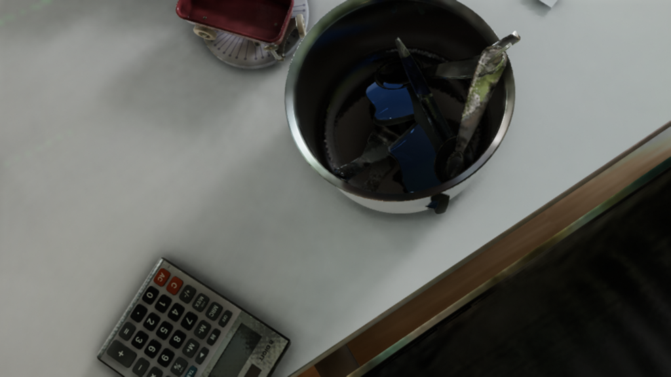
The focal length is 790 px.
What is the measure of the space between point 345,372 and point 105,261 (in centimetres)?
71.7

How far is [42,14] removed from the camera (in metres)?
0.767

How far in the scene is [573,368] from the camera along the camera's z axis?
32.89 inches

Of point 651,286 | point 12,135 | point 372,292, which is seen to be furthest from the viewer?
point 651,286

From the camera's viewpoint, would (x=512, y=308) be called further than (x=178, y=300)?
Yes

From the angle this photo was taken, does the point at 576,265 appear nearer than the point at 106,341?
No

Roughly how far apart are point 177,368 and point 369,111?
0.903ft

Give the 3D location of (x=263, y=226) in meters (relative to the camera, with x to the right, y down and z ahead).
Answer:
(-0.064, 0.034, 0.692)

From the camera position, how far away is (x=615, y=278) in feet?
2.794

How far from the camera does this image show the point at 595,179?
1399 mm

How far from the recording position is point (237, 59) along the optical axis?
2.367ft

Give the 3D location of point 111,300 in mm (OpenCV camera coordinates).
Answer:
(-198, 99, 694)

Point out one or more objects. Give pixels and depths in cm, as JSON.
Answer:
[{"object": "metal utensil", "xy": [451, 150], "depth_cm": 63.4}, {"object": "pen", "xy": [430, 103], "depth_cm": 64.2}]

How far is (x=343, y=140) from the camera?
698 millimetres

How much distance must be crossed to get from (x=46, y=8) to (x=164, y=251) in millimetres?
276

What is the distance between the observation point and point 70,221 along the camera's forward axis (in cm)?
71.5

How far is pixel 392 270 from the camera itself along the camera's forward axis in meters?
0.670

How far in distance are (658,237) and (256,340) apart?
47.1 centimetres
